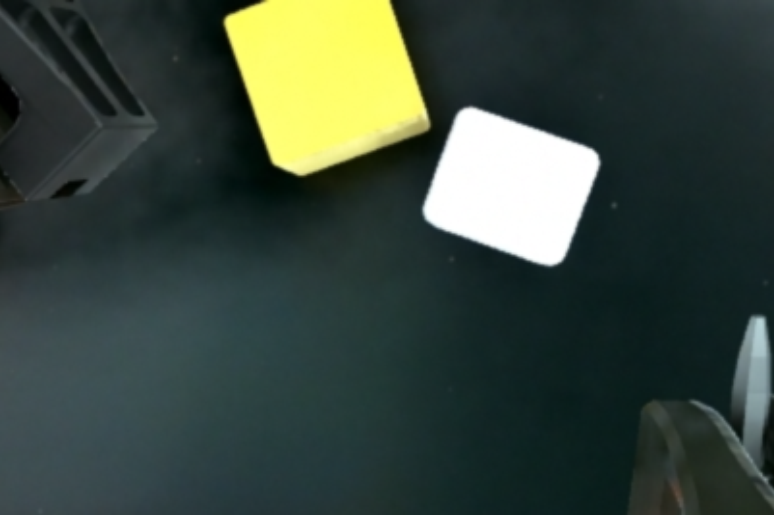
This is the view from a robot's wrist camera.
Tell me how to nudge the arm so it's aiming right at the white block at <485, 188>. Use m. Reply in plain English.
To aim the arm at the white block at <485, 188>, jog it 0.011 meters left and 0.000 meters up.
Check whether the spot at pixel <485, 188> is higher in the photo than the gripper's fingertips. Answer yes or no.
Yes.
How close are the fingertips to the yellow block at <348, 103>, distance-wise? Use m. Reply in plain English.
The yellow block at <348, 103> sits 0.129 meters from the gripper's fingertips.
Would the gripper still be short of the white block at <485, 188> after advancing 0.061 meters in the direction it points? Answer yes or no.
yes
